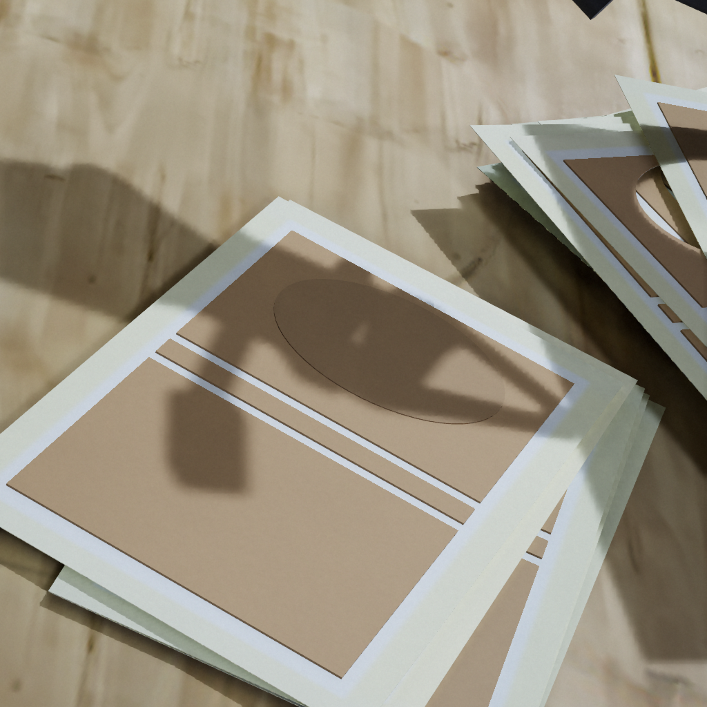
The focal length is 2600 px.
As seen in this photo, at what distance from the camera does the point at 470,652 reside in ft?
2.878

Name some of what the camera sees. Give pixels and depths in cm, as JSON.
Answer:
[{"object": "rectangular tan panel", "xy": [344, 335], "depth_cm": 99.6}]

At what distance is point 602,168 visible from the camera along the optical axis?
3.616ft

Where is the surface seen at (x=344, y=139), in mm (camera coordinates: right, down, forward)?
(-4, -94, 1140)

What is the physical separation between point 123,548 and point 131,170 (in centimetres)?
25.1

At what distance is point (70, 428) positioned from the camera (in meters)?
0.897

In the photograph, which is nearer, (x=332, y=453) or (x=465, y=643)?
(x=465, y=643)

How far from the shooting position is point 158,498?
2.895 feet

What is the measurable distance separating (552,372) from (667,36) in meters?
0.362

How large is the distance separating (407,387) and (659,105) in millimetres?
248

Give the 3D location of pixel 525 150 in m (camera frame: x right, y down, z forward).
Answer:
(0.073, -0.085, 1.095)

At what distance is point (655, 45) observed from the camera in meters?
1.320

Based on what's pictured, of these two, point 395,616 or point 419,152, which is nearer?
point 395,616

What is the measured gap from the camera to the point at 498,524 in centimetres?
93.4

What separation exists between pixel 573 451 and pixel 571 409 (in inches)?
0.95

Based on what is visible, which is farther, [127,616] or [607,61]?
[607,61]

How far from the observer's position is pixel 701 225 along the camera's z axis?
3.568ft

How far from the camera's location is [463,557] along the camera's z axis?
0.911 metres
